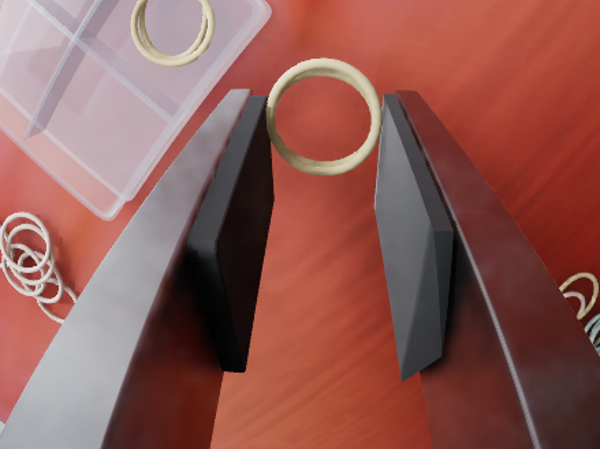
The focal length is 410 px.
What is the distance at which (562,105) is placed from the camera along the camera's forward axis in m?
0.092

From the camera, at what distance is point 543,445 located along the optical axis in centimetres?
2.0

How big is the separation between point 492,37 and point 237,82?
0.211ft

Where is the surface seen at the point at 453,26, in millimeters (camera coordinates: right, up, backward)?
(37, 47, -85)

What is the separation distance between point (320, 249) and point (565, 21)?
0.092 m

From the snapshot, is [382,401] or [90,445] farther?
[382,401]

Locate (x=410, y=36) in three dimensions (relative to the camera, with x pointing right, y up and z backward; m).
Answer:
(0.026, 0.044, -0.086)

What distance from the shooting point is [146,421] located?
0.027 metres

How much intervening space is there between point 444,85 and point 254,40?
0.156ft

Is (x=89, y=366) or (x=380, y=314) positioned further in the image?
(x=380, y=314)

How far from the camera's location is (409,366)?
47mm

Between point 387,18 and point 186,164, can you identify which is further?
point 387,18

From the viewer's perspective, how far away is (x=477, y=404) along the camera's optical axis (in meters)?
0.030

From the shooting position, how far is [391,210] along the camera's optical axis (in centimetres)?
6.1

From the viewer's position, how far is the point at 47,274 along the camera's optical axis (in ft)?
0.383

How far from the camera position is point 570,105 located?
9.1 cm

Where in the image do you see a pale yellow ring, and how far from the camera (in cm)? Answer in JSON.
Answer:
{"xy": [212, 14], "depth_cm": 8.0}

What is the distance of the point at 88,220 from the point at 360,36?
9.4 centimetres
